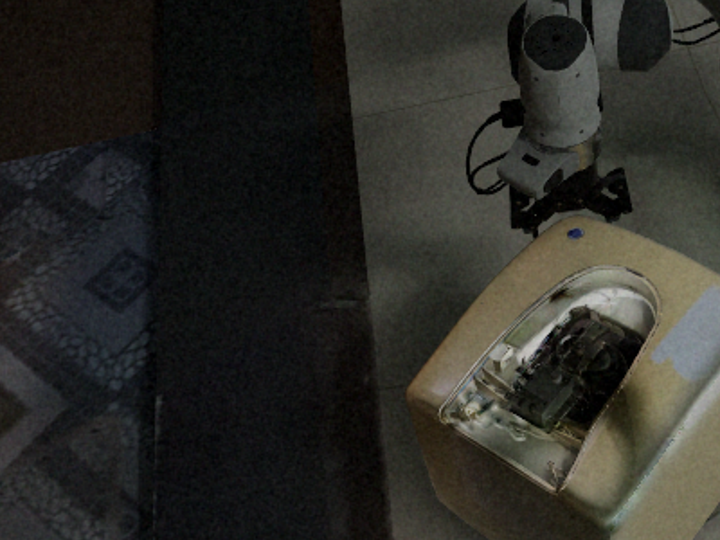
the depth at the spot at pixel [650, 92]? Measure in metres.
2.16 meters

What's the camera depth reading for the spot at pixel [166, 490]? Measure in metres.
1.86 meters

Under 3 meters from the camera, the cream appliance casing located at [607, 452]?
yes

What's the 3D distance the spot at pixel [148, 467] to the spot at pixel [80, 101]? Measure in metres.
0.94 meters

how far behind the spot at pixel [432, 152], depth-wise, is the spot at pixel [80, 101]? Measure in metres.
0.40 meters

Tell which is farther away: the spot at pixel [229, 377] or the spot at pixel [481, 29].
the spot at pixel [481, 29]

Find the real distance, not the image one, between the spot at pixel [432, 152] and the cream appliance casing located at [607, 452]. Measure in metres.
0.91 meters

